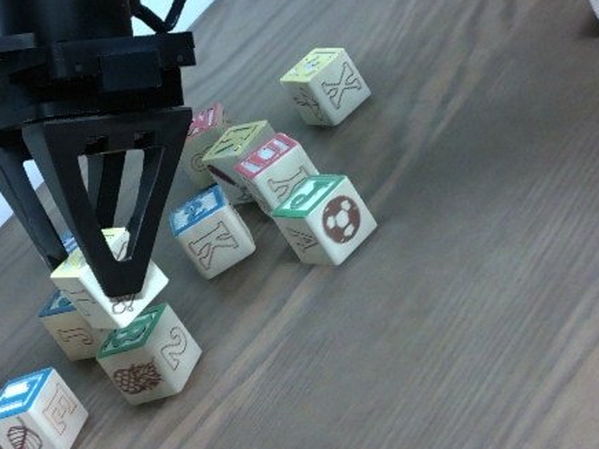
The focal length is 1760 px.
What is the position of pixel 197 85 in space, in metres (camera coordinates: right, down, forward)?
(-0.065, -0.088, 1.122)

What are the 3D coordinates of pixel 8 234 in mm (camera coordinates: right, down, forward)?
(-179, 6, 1085)

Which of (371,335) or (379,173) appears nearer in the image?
(371,335)

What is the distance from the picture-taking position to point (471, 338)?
27.30 inches

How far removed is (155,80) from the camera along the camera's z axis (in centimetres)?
69.4

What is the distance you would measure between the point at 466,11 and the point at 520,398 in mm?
384

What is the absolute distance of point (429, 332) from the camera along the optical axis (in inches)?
28.13

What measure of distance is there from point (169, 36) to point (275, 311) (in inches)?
6.37

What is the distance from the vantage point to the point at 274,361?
0.766 m

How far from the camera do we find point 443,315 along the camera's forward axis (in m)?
0.720

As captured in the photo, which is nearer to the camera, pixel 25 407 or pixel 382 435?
pixel 382 435

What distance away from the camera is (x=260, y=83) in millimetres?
1064

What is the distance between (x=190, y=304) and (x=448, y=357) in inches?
8.02

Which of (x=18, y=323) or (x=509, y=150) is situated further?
(x=18, y=323)

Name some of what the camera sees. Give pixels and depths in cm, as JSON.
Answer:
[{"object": "letter block", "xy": [136, 349], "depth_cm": 77.9}, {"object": "toy block", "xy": [215, 249], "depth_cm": 86.4}, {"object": "yellow topped block", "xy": [73, 268], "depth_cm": 72.3}]

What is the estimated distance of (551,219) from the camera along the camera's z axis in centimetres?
73.7

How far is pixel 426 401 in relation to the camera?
674 mm

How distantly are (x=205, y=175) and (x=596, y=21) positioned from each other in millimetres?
233
